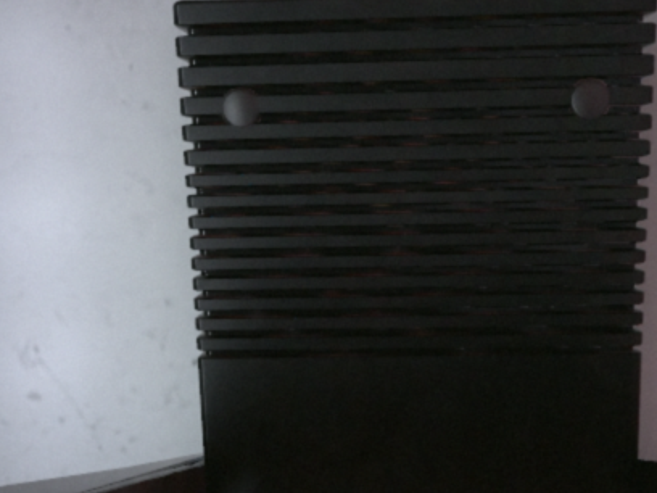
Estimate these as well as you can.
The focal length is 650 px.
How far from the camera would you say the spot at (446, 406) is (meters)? 0.10
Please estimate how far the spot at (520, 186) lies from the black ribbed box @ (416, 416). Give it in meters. 0.04
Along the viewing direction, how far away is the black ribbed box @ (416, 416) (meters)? 0.10
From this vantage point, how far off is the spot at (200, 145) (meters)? 0.10
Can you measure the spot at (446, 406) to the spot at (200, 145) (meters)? 0.05
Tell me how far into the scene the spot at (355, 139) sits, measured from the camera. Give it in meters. 0.09
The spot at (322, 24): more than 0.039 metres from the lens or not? Yep.
